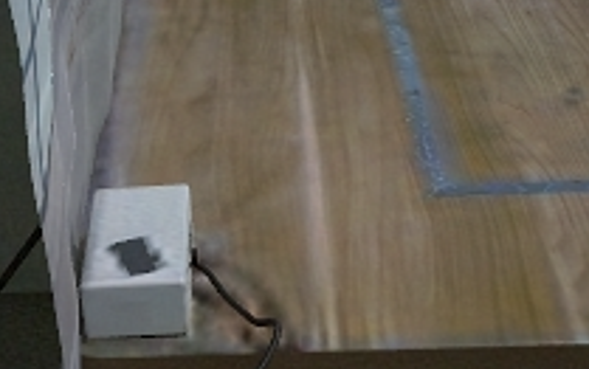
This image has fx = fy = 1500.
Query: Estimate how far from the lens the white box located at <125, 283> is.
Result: 39.5 inches
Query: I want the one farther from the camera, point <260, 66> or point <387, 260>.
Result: point <260, 66>
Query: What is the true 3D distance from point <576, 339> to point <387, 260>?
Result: 6.3 inches
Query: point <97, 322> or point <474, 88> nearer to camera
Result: point <97, 322>
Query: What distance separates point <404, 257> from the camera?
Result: 43.9 inches
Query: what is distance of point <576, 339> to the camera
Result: 40.1 inches
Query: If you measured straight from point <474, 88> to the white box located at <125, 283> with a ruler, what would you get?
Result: 19.1 inches
